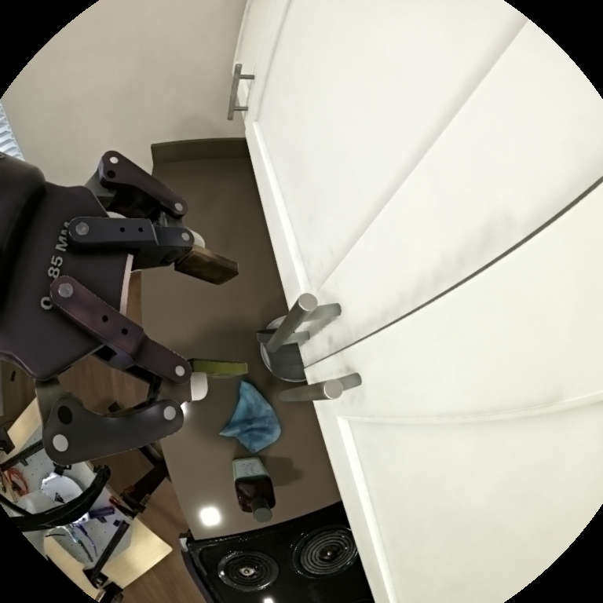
1. For my depth test, please say which of pixel (102, 402) and the blue towel at (260, 429) is the farther object.
Pixel (102, 402).
2. What's the distance between the bottle at (256, 480) and the blue towel at (260, 429)?
24.4 cm.
3. Check which of the bottle at (256, 480) and pixel (118, 400) is farther from the camera.
Pixel (118, 400).
4. Please compare pixel (268, 116) and pixel (386, 566) and say which is nearer to the camera.
Pixel (386, 566).
